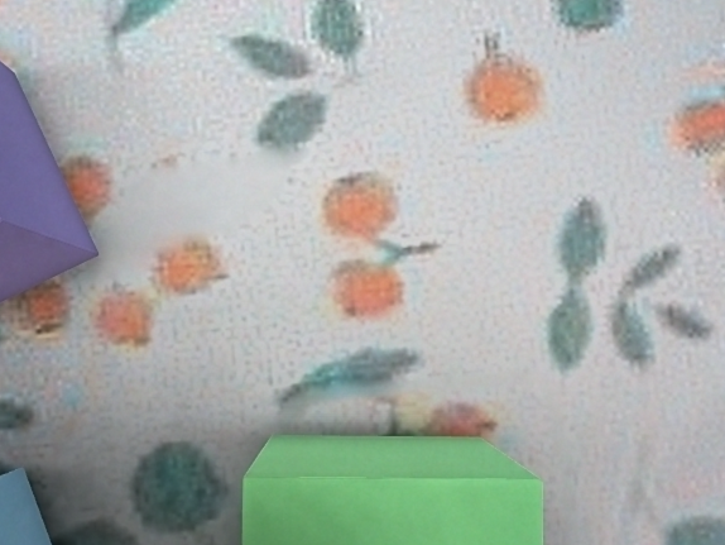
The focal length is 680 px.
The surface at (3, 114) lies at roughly 20.3 cm from the camera.
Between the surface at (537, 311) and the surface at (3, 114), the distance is 18.1 cm.
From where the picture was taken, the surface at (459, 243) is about 23.8 cm away.
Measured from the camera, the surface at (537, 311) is 23.6 cm away.
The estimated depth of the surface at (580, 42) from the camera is 24.6 cm.
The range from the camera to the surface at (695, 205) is 24.2 cm.
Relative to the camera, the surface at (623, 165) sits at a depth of 24.2 cm.
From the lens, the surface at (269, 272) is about 23.4 cm away.
